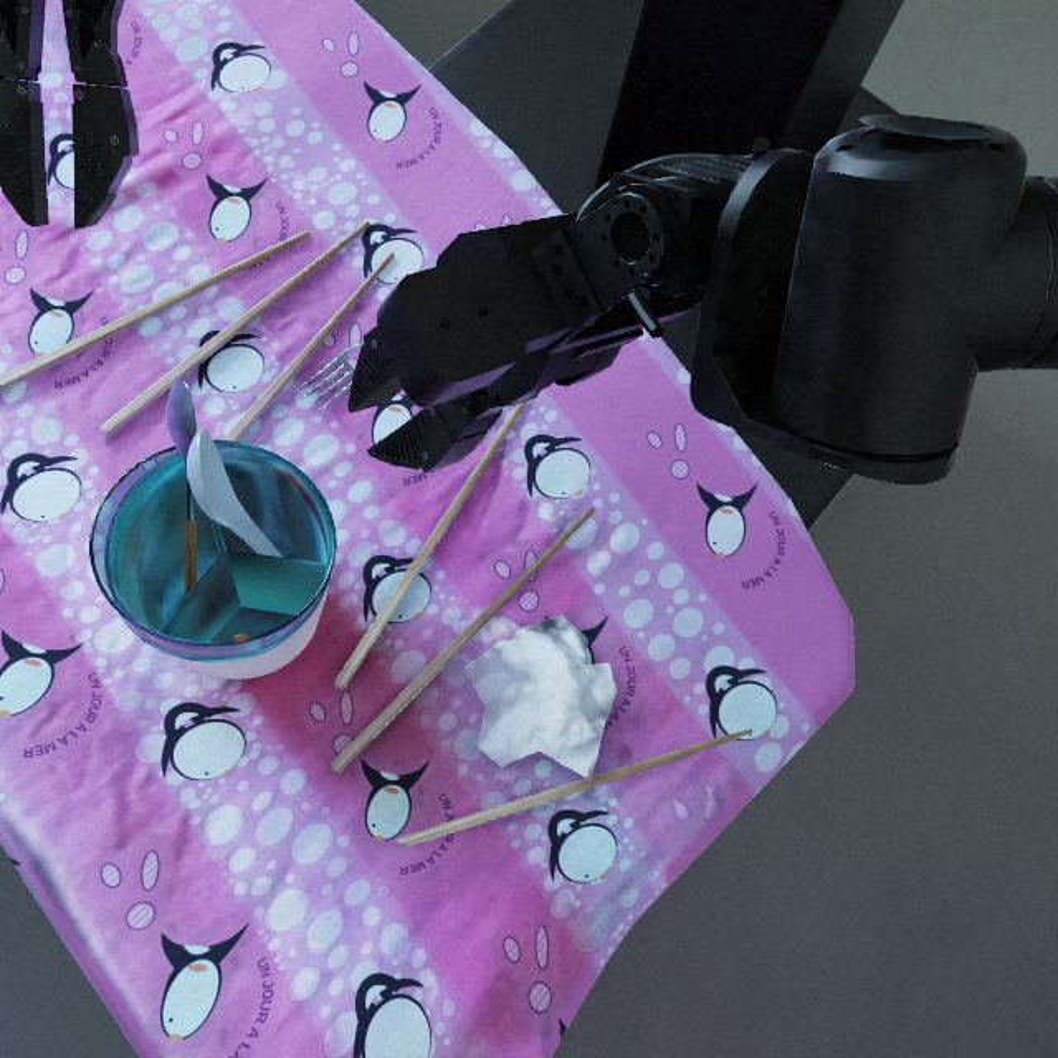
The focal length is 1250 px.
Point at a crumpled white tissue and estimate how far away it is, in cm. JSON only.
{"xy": [526, 676], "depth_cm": 77.6}
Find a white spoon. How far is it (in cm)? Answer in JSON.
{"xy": [222, 501], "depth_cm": 70.8}
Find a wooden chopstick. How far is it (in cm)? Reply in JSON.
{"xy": [25, 374], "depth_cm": 81.8}
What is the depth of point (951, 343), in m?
0.458
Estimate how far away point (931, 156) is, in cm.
43.3
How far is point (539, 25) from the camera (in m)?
1.268
